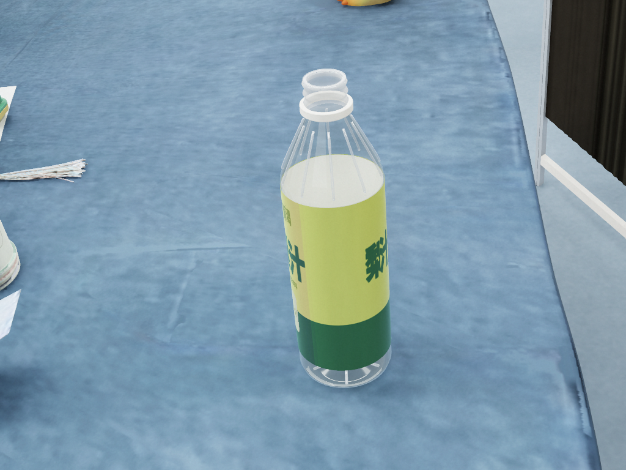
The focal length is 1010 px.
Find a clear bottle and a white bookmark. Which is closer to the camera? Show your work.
Clear bottle: at (334, 285), depth ≈ 61.3 cm
White bookmark: at (57, 170), depth ≈ 93.8 cm
Compare the depths: 61.3 < 93.8
Closer: clear bottle
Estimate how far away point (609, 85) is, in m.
1.914
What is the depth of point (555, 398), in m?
0.645
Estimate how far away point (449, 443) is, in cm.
61.9
